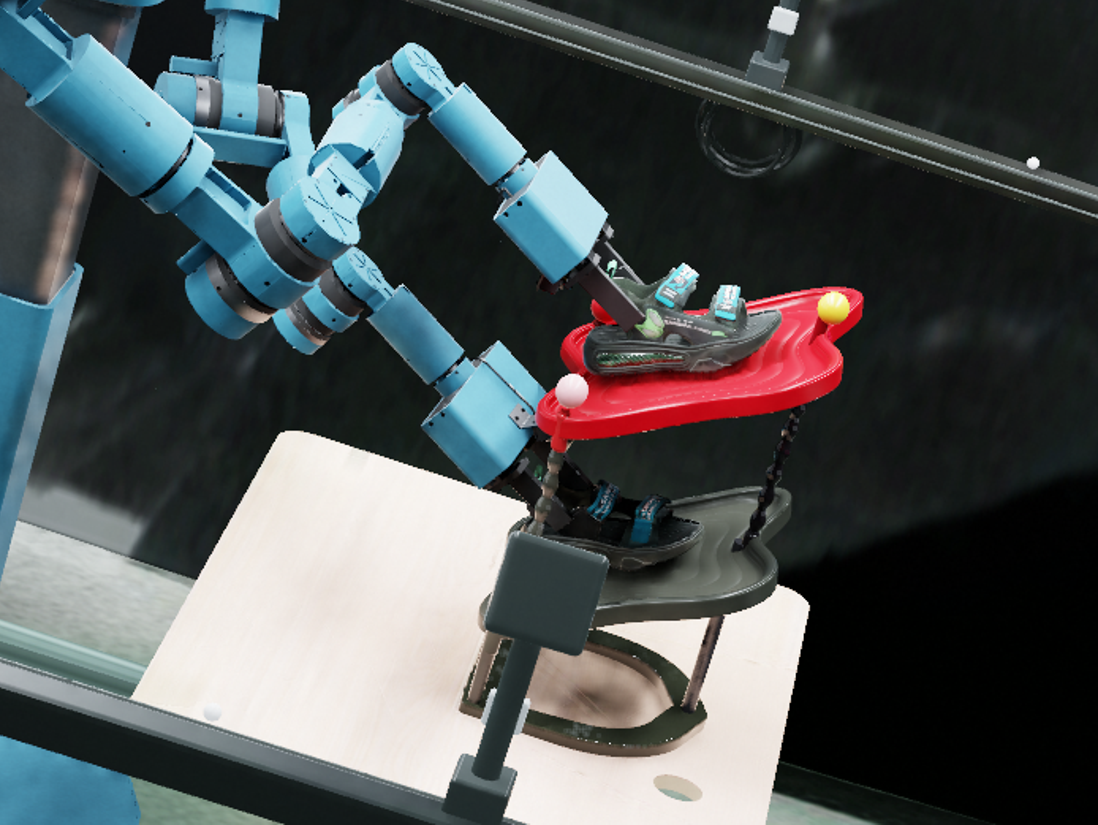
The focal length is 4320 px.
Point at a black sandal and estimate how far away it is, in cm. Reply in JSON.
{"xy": [674, 339], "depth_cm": 408.5}
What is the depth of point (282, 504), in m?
4.439
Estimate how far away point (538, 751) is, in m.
4.097
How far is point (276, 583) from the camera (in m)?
4.261
